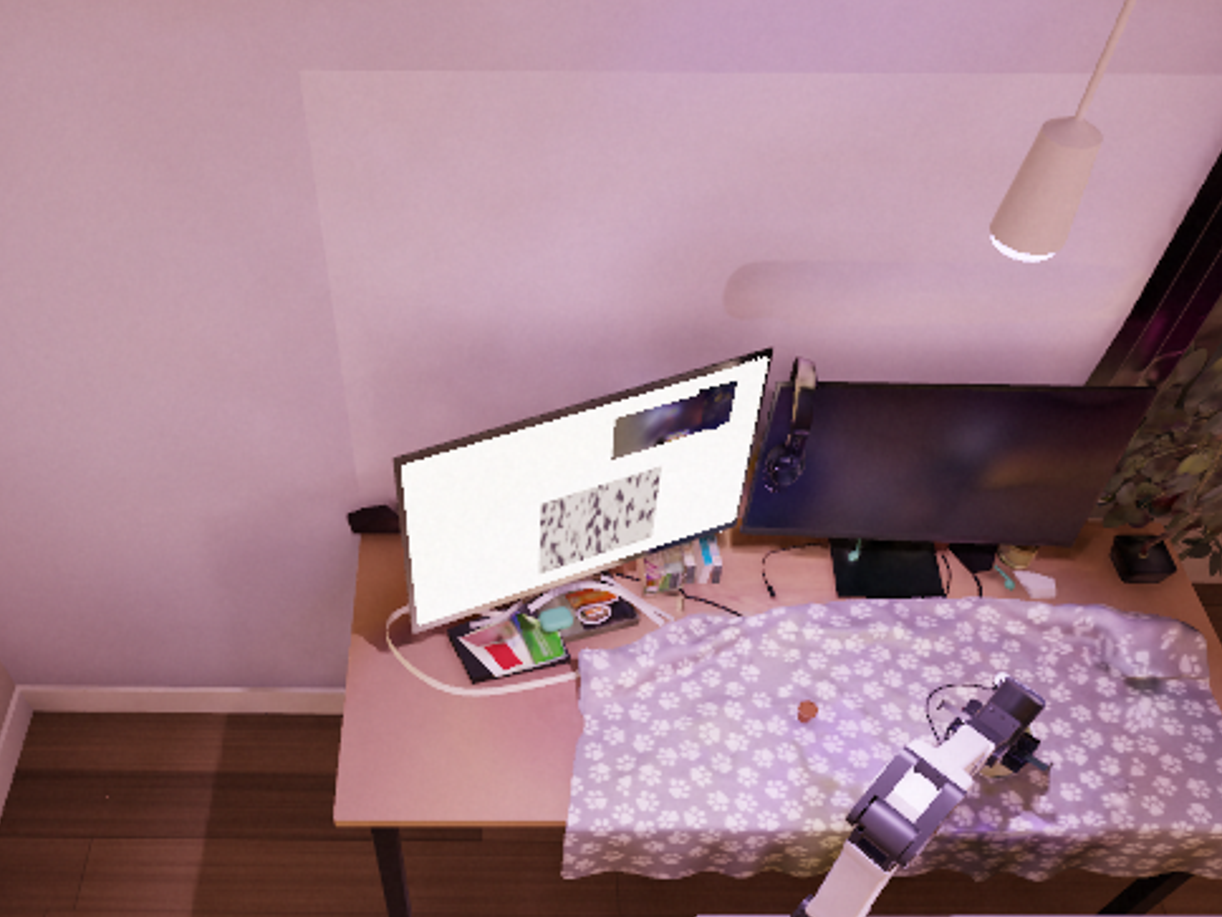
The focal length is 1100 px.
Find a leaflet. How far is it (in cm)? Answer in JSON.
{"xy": [488, 645], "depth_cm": 194.8}
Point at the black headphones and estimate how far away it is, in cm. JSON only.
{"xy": [781, 461], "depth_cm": 178.6}
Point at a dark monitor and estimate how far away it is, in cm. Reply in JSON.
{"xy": [910, 440], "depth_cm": 180.9}
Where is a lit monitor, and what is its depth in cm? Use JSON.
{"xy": [617, 458], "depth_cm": 172.8}
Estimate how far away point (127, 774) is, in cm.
263.9
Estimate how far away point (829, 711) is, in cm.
188.7
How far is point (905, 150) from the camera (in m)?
1.54
